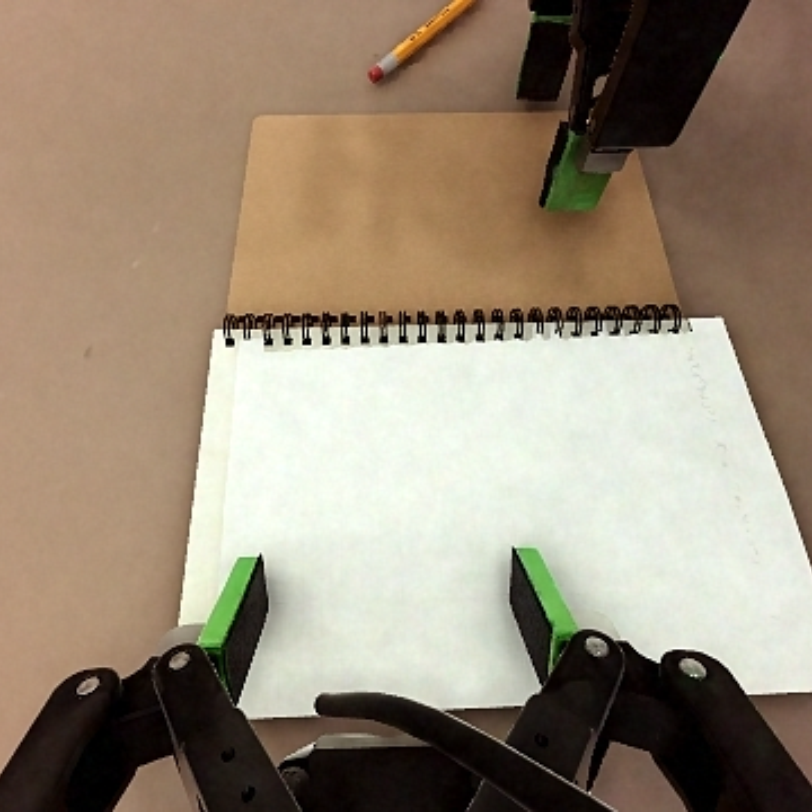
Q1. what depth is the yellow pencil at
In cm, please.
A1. 25.0cm

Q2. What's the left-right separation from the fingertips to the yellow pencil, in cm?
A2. 0.6cm left

